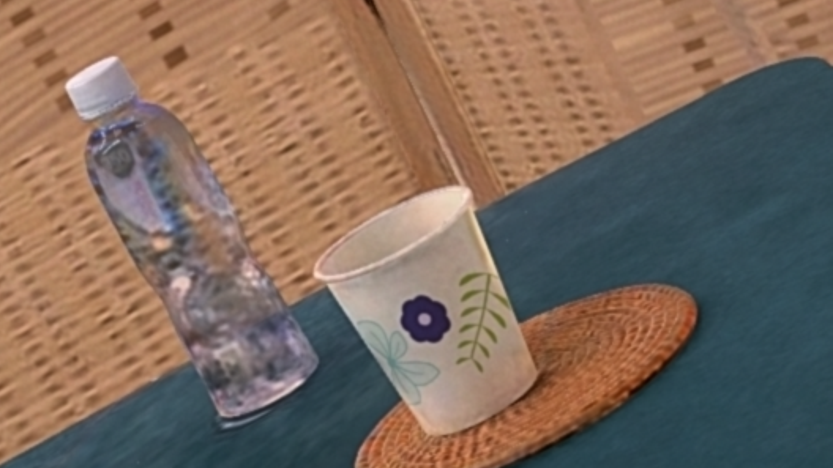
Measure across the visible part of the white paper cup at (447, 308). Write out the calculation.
Real size ≈ 6.0 cm
Edges: (369, 348), (501, 282)
Apparent size = √((501 - 369)² + (348 - 282)²) = 148 px
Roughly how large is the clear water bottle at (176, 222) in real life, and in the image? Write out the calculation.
Real size ≈ 15.2 cm
Edges: (113, 110), (277, 400)
Apparent size = √((277 - 113)² + (400 - 110)²) = 333 px
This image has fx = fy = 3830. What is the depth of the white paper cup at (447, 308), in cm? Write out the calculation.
Depth = focal length · real size / apparent size = 3830 · 6.0 / 148 = 155.3 cm
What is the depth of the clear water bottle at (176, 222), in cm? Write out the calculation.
Depth = focal length · real size / apparent size = 3830 · 15.2 / 333 = 174.8 cm
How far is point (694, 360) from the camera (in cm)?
151.5
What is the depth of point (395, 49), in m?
2.233
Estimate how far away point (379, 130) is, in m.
2.239
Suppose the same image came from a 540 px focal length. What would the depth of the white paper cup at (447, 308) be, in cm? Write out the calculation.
Depth = focal length · real size / apparent size = 540 · 6.0 / 148 = 21.9 cm
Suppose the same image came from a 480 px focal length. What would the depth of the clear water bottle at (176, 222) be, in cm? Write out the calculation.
Depth = focal length · real size / apparent size = 480 · 15.2 / 333 = 21.9 cm
